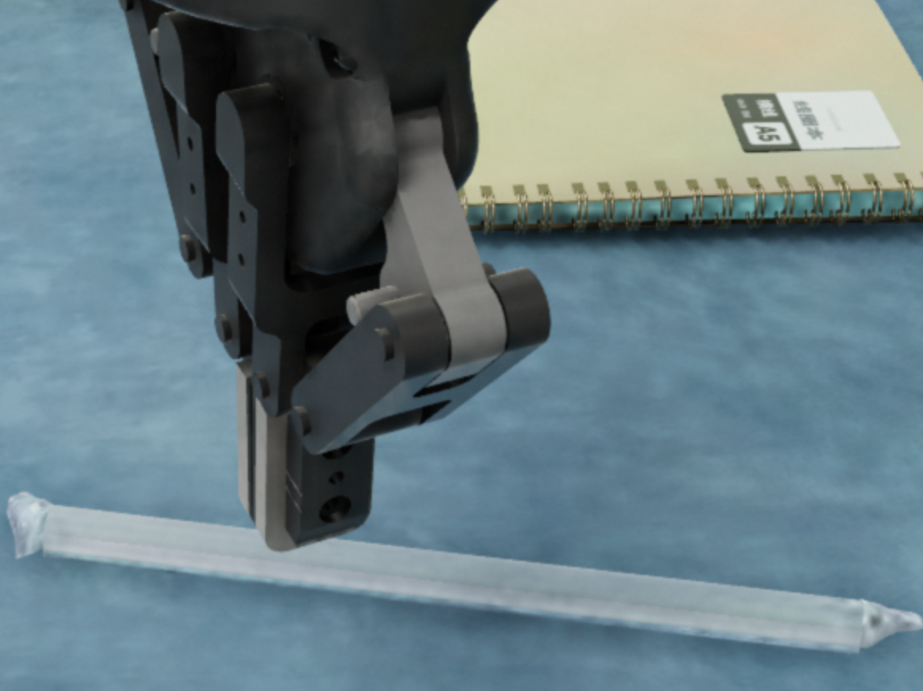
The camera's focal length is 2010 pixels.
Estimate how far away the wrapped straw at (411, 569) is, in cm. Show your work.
True span ≈ 21.5 cm
Opposite edges: (11, 524), (922, 628)
Span in the image = √((922 − 11)² + (628 − 524)²) = 917 px
Distance from the camera = focal length × true span / span in the image = 2010 × 21.5 / 917 = 47.1 cm
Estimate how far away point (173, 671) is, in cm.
45.1
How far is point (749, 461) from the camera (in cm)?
51.9
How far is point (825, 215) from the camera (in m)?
0.61
